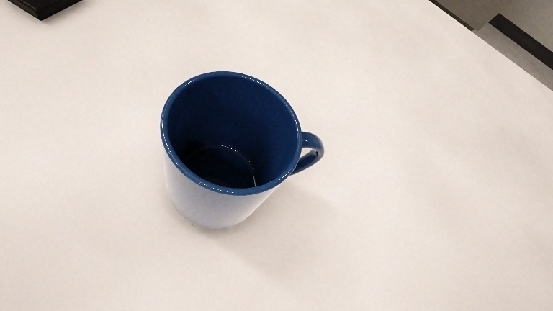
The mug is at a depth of 23.8 cm.
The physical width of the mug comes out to 9.6 cm.
